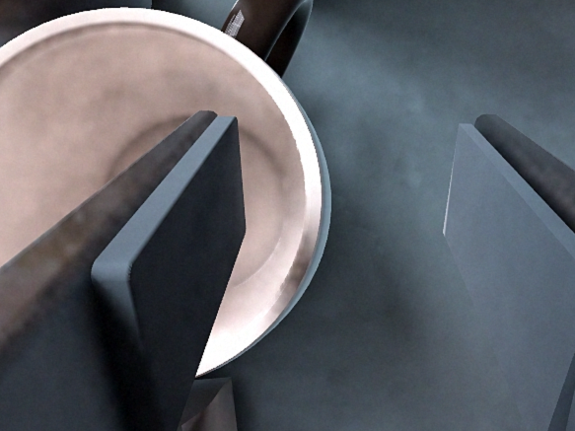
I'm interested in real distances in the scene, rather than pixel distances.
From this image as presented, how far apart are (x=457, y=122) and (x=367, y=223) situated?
53 mm

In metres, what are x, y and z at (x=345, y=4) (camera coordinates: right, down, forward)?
(0.022, -0.080, 0.166)

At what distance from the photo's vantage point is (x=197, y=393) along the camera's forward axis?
15.0 cm

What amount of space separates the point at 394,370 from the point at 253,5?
0.133m

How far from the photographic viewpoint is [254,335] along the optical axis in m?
0.086

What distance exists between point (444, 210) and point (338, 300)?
0.173ft

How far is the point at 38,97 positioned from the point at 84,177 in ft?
0.149

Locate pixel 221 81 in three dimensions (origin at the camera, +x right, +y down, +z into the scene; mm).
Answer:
(-20, -41, 137)

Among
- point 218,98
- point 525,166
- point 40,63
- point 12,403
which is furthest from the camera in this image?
point 218,98

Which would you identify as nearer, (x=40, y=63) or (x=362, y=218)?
(x=40, y=63)

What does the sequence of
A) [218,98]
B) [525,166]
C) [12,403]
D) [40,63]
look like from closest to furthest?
[12,403] < [525,166] < [40,63] < [218,98]

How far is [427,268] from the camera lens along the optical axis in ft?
0.548

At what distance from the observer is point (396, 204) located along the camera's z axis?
167mm

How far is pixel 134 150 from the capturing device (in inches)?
6.19

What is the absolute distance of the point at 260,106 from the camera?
141mm

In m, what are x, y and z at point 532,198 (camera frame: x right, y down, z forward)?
(0.026, -0.002, 0.045)

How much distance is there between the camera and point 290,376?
165 millimetres

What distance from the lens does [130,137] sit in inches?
6.14

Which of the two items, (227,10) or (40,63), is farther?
(227,10)

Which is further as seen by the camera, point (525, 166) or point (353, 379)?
point (353, 379)

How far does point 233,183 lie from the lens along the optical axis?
0.070 metres

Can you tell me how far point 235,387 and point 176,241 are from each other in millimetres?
133

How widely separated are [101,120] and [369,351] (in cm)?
12.1
